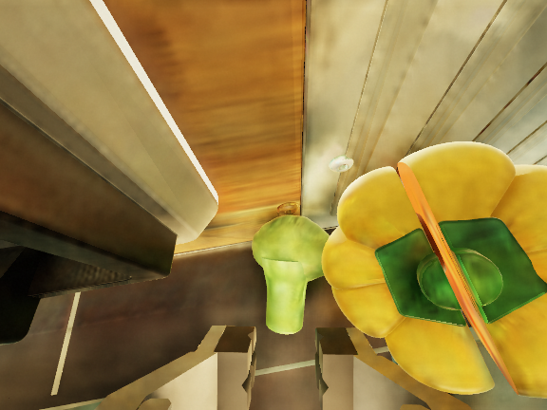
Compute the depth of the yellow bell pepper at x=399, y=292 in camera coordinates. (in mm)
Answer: roughly 42 mm
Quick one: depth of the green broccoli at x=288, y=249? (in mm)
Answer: roughly 77 mm
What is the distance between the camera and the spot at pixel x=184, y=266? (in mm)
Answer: roughly 107 mm
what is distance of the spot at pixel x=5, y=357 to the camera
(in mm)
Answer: roughly 97 mm
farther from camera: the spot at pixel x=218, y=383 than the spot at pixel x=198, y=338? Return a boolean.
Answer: false
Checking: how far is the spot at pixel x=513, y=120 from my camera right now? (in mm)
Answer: roughly 56 mm
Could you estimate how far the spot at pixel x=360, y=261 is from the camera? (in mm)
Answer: roughly 45 mm
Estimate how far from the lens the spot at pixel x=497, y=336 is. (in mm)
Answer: roughly 36 mm
